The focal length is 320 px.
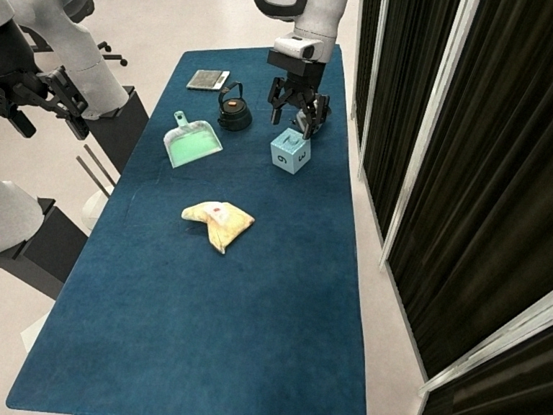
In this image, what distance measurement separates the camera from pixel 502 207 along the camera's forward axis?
583 millimetres

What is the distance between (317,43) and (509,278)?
1.835 ft

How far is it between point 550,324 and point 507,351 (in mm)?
138

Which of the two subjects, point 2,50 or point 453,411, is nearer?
point 2,50

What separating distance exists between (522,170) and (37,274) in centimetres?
108.0

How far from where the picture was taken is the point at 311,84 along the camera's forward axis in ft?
2.19

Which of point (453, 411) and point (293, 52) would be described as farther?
point (453, 411)

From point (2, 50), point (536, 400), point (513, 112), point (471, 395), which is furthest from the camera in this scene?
point (471, 395)

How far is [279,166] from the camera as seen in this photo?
81.8 centimetres

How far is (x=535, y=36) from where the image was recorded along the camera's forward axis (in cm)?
46.7

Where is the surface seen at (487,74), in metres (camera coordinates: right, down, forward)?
(0.375, -0.236, 0.575)

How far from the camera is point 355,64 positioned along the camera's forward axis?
5.756 feet

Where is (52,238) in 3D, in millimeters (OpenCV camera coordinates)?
(-560, 78, 812)

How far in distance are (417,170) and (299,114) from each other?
1.200 feet

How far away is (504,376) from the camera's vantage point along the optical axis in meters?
0.56

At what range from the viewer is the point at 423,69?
32.89 inches

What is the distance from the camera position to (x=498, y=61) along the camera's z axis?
0.54 m

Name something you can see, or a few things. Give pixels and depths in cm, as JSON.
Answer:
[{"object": "light green dustpan", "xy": [180, 149], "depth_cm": 89.8}, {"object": "black kettle lid", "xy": [232, 105], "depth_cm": 88.8}, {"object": "light blue cube", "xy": [289, 145], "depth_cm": 76.6}]
